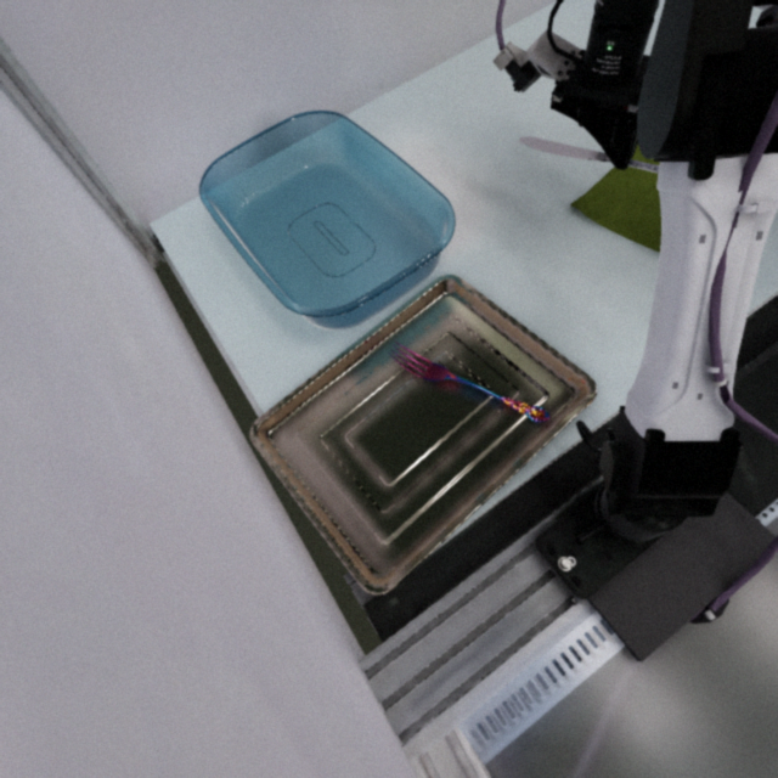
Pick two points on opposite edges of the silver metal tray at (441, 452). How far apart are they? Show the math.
Physical size ≈ 35.0 cm
Opposite edges: (309, 518), (519, 322)
Size in pixels = √((519 - 309)² + (518 - 322)²) = 287 px
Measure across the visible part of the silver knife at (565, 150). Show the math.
Physical size ≈ 11.8 cm
Opposite edges: (519, 140), (610, 160)
Size in pixels = √((610 - 519)² + (160 - 140)²) = 93 px
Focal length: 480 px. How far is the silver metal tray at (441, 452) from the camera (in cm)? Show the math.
Distance = focal length × physical size / size in pixels = 480 × 35.0 / 287 = 58.5 cm
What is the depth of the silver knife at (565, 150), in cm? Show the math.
Distance = focal length × physical size / size in pixels = 480 × 11.8 / 93 = 60.9 cm
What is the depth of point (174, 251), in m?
0.77
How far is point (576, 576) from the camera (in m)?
0.46
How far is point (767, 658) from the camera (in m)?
0.43
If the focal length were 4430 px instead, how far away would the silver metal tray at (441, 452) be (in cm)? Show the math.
Distance = focal length × physical size / size in pixels = 4430 × 35.0 / 287 = 540.2 cm
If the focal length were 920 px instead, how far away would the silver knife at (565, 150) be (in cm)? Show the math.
Distance = focal length × physical size / size in pixels = 920 × 11.8 / 93 = 116.7 cm
